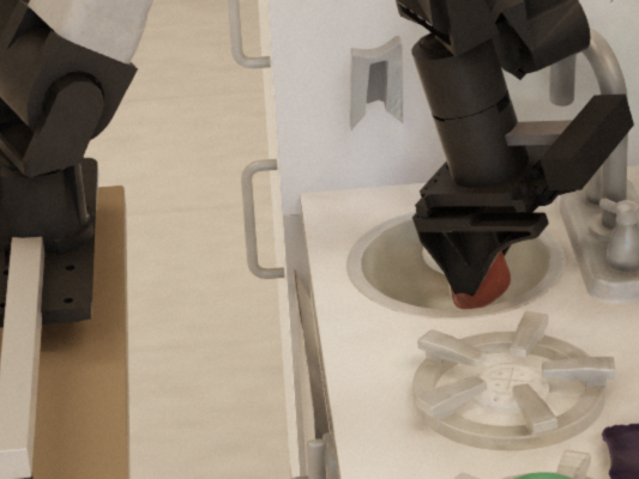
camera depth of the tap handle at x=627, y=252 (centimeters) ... 168
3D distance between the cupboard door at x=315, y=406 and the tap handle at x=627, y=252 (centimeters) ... 25
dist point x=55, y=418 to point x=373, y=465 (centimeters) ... 23
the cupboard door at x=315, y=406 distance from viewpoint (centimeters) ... 171
